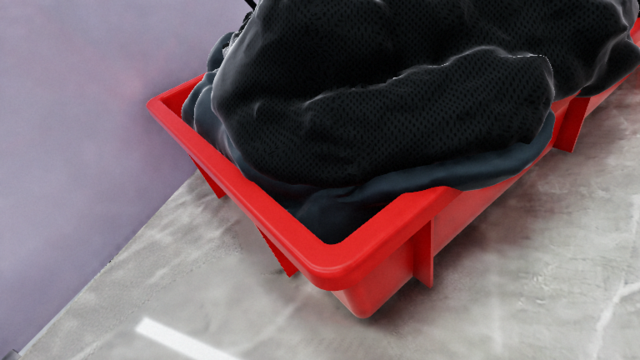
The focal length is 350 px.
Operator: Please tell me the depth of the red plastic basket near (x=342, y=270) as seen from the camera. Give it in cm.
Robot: 13.1 centimeters.
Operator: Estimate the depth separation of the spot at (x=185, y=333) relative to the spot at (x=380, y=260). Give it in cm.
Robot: 8.1 centimeters.
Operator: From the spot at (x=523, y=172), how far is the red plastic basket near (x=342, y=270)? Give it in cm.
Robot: 18.4 centimeters.
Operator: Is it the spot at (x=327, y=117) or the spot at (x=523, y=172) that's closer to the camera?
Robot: The spot at (x=327, y=117).
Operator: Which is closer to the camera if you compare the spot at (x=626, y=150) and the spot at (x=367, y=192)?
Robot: The spot at (x=367, y=192).
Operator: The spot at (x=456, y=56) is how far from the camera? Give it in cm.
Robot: 16.6 centimeters.
